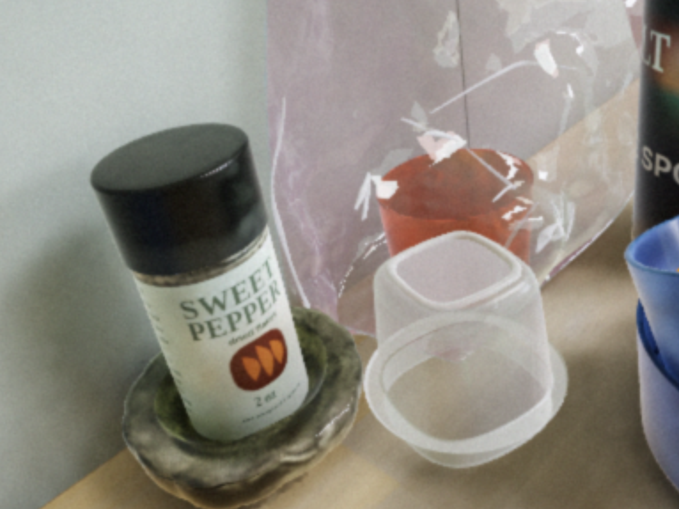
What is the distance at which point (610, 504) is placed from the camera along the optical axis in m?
0.21

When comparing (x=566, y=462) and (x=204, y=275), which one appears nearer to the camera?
(x=204, y=275)

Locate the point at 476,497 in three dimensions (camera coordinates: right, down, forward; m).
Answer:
(0.046, 0.081, 0.226)

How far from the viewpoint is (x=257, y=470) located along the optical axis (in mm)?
222

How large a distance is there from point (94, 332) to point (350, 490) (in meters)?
0.11

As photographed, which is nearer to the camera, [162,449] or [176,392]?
[162,449]

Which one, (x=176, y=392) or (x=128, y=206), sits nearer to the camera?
(x=128, y=206)

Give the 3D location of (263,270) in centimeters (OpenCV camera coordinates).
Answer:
(-2.5, 0.5, 22.0)

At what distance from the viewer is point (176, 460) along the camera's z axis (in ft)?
0.75

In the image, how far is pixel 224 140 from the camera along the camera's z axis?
0.685 ft

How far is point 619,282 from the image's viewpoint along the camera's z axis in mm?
308

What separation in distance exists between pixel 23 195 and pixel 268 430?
11.5 centimetres

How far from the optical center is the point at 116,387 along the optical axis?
0.28 metres

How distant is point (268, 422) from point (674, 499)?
0.446ft

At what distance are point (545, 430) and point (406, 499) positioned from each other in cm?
5.7

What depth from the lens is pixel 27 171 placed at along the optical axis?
230 millimetres

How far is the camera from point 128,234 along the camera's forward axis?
199 mm
